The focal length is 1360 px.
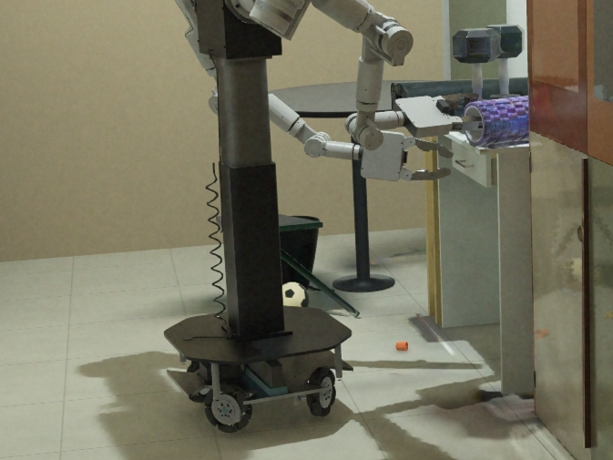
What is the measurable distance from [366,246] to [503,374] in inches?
56.87

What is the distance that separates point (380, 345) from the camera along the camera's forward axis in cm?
478.7

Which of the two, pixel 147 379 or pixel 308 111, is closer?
pixel 147 379

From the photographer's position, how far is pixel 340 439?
154.59 inches

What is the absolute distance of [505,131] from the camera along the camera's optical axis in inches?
160.87

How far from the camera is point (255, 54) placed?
3.815 meters

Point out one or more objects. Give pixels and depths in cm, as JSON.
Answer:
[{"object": "black dumbbell", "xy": [465, 48], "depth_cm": 424.3}, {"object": "cabinet", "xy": [567, 51], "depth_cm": 346.7}]

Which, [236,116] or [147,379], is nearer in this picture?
[236,116]

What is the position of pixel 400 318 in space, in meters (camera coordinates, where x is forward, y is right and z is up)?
(5.108, 0.354, -0.333)

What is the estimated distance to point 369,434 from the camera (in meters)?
3.950

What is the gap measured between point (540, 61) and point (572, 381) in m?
0.875

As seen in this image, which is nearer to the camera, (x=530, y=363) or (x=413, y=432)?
(x=413, y=432)

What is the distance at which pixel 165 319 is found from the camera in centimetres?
525.6

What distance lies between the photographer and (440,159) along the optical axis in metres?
4.826

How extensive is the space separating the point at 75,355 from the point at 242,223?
1185mm

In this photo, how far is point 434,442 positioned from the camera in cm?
386.8

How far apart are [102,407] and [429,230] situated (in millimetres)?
1443

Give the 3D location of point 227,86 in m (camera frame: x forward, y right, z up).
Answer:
(3.896, -0.227, 0.410)
